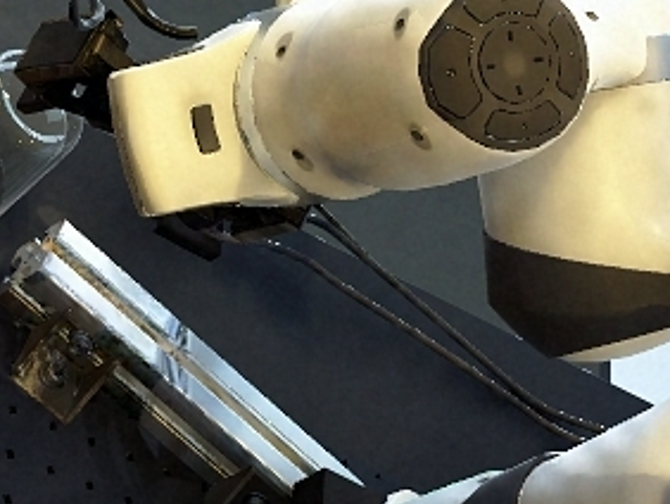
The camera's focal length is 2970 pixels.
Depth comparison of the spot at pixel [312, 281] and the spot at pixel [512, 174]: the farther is the spot at pixel [312, 281].
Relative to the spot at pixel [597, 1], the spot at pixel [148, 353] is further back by 0.32 m.
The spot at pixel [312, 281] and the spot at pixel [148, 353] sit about 0.21 m from each other.
